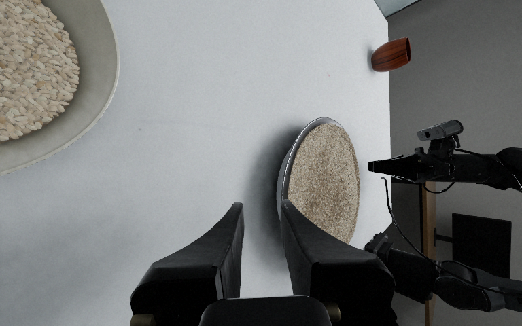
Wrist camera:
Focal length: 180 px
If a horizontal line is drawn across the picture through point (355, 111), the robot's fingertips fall below it.
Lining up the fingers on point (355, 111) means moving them 234 millimetres to the right and 56 millimetres up.
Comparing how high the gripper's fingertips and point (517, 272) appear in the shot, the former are higher.
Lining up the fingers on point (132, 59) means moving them 103 millimetres to the left and 106 millimetres up.
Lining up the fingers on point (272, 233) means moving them 15 millimetres to the right and 98 millimetres down.
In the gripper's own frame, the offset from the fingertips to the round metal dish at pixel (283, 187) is 26 millimetres to the right, 20 millimetres down and 85 millimetres forward.
